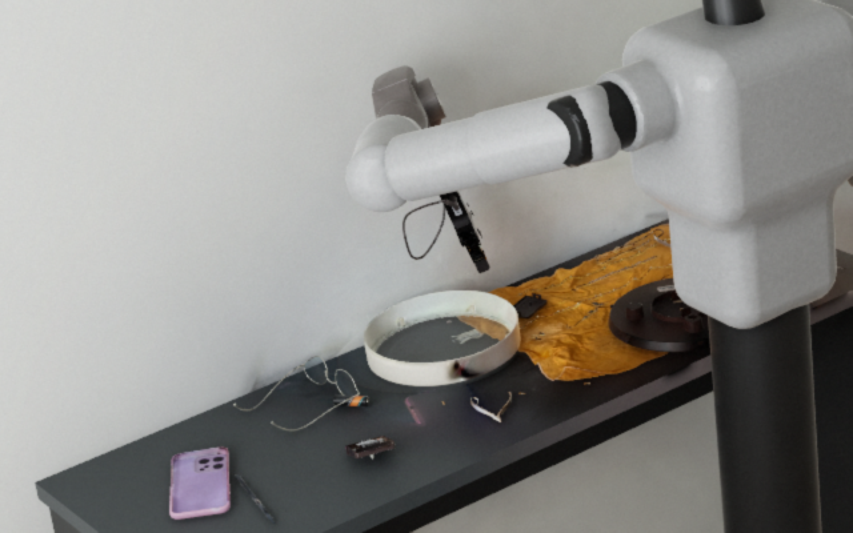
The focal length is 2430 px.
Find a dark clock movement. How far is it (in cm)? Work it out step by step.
Location: (363, 448)
Edge pixels: (347, 454), (394, 442)
Size in pixels = √((394 − 347)² + (454 − 442)²) = 49 px
Real size ≈ 6.4 cm
Depth = focal length × real size ÷ size in pixels = 2430 × 6.4 ÷ 49 = 317.4 cm
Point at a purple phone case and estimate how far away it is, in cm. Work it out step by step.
Location: (199, 493)
Edge pixels: (170, 483), (228, 482)
Size in pixels = √((228 − 170)² + (483 − 482)²) = 58 px
Real size ≈ 7.8 cm
Depth = focal length × real size ÷ size in pixels = 2430 × 7.8 ÷ 58 = 326.8 cm
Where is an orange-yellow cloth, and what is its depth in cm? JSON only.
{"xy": [593, 348], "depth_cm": 339.8}
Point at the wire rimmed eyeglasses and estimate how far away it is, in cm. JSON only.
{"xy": [313, 364], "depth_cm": 338.8}
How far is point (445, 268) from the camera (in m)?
3.57
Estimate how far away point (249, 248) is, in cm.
336.2
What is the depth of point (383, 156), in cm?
299.2
